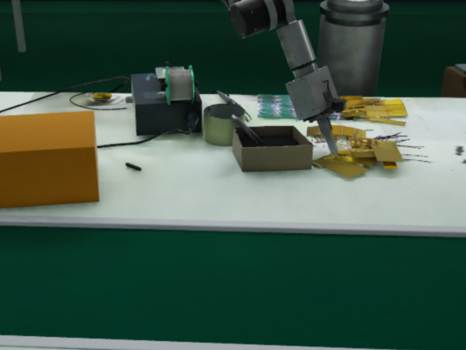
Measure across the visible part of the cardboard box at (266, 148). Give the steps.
Actual size ≈ 16.5 cm
Edge pixels: (231, 149), (313, 147)
Apparent size = √((313 − 231)² + (149 − 147)²) = 82 px
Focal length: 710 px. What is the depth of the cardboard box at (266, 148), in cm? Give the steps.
Depth = focal length × actual size ÷ apparent size = 710 × 16.5 ÷ 82 = 142.9 cm
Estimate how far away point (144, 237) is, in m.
1.20
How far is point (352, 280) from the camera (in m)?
1.08
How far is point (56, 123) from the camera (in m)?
1.32
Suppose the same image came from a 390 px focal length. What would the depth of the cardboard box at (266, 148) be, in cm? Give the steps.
Depth = focal length × actual size ÷ apparent size = 390 × 16.5 ÷ 82 = 78.5 cm
